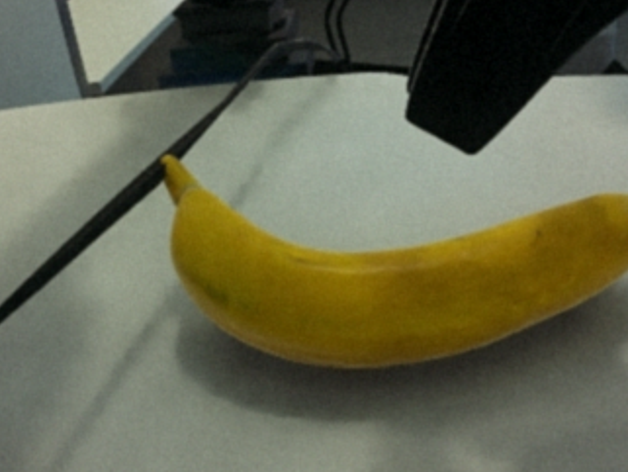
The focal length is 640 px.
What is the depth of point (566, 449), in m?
0.178
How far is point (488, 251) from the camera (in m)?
0.203
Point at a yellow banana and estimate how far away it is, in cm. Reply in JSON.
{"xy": [214, 263], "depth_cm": 21.0}
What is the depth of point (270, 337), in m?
0.205
